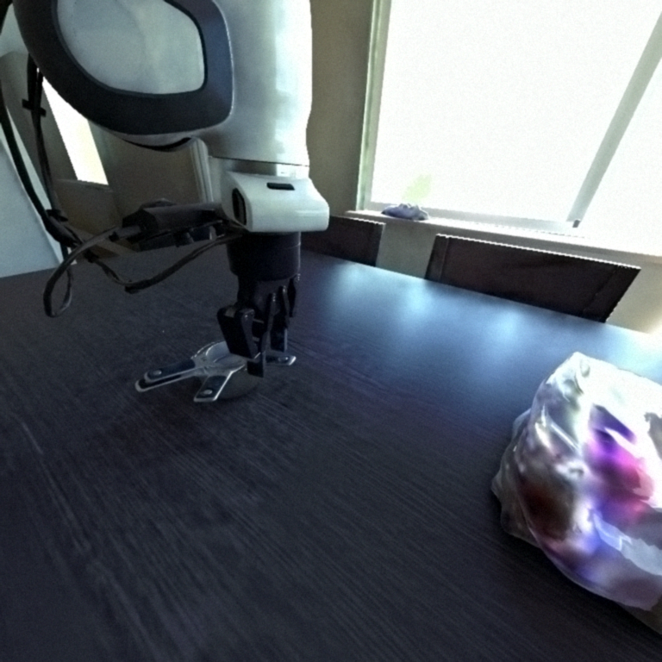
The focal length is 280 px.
camera-to-smallest metal measuring cup located at (218, 357) distance: 0.411 metres
lens-to-point (157, 416) distance: 0.345 metres
farther from lens, point (298, 103) or point (38, 234): point (38, 234)
